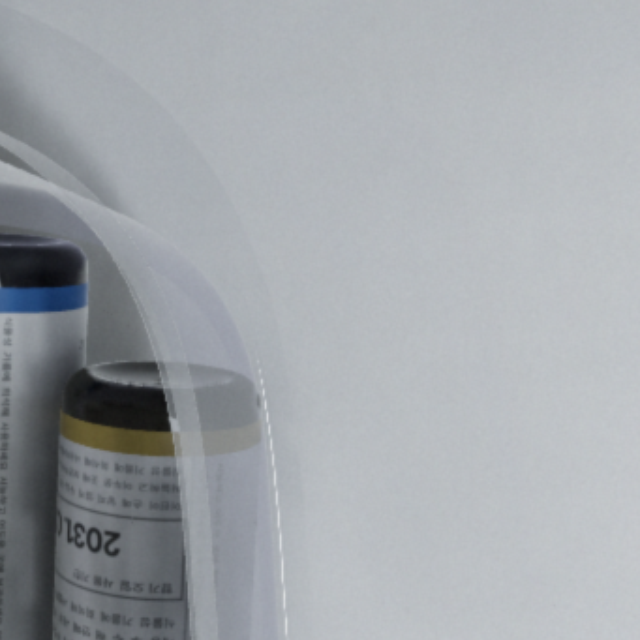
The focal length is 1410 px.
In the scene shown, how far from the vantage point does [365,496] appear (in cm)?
20.4

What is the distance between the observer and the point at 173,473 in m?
0.155

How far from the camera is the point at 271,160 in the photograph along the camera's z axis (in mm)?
202

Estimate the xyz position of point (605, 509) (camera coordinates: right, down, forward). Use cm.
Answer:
(3.9, 2.6, 19.8)

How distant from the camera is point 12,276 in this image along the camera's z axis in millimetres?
160

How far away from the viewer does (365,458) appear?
0.204 m

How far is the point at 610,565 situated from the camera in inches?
7.82

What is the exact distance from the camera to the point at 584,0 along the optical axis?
19.1 cm

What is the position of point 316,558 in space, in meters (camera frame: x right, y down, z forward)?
(-0.001, 0.035, 0.207)

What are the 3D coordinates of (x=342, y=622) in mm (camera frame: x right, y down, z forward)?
(3, 44, 207)

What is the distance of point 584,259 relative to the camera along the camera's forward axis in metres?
0.195

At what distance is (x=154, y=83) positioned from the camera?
0.204 meters

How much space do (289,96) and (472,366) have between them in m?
0.046

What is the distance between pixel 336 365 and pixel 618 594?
0.164ft
